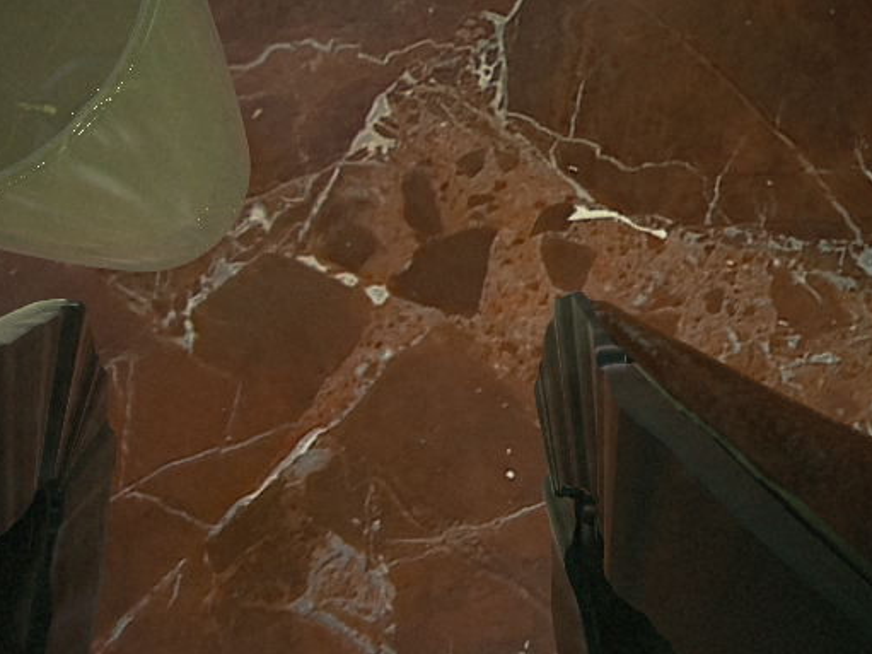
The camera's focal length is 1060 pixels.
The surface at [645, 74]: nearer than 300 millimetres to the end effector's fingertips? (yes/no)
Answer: yes
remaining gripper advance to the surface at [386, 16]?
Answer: About 240 millimetres along the axis.
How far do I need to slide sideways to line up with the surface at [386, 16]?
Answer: Around 1 millimetre to the right.
